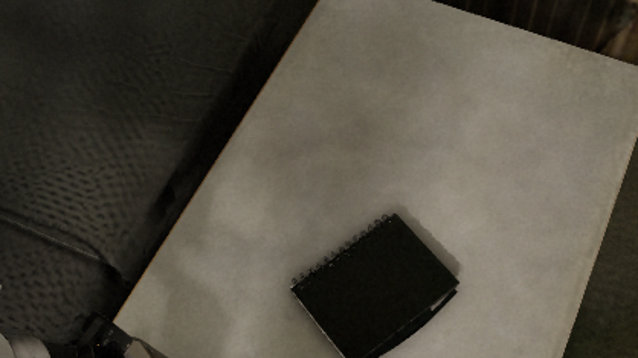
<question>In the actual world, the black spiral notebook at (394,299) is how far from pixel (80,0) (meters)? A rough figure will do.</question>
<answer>~0.81 meters</answer>
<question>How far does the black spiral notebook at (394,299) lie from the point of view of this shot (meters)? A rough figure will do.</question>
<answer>~0.93 meters</answer>
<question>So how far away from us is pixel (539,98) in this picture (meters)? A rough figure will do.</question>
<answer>~1.10 meters</answer>
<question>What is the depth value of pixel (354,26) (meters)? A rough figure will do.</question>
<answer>~1.20 meters</answer>
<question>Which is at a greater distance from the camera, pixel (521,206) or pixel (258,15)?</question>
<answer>pixel (258,15)</answer>
